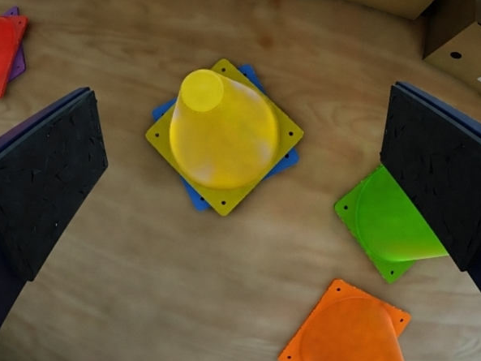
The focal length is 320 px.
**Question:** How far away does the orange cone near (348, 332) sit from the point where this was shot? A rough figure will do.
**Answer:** 27 centimetres

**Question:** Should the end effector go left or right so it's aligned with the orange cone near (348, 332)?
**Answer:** Right

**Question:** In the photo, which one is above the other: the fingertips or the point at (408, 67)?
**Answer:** The point at (408, 67)

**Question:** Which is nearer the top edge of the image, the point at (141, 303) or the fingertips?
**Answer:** The fingertips

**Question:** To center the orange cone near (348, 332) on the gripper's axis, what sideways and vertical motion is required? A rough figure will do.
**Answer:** Right: 10 centimetres; down: 26 centimetres

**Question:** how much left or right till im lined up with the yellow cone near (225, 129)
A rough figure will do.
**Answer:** Left: 1 centimetre

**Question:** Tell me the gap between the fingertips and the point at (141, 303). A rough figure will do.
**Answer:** 34 centimetres

